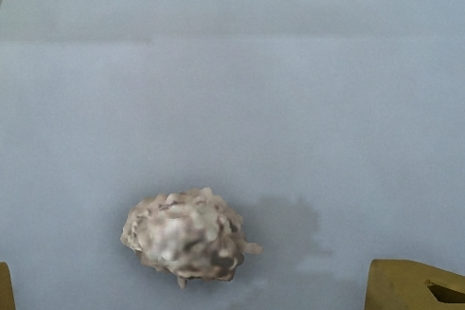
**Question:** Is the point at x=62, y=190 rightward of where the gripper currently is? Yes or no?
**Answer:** No.

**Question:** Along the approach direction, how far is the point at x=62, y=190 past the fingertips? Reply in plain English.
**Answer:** In the pointing direction, the distance still to close between the jaws and the point at x=62, y=190 is 3.9 cm.

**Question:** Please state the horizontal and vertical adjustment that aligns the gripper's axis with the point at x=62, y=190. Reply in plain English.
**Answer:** Aligning the claw with the point at x=62, y=190 in gripper coordinates takes 2.3 cm to the left and 1.6 cm down.

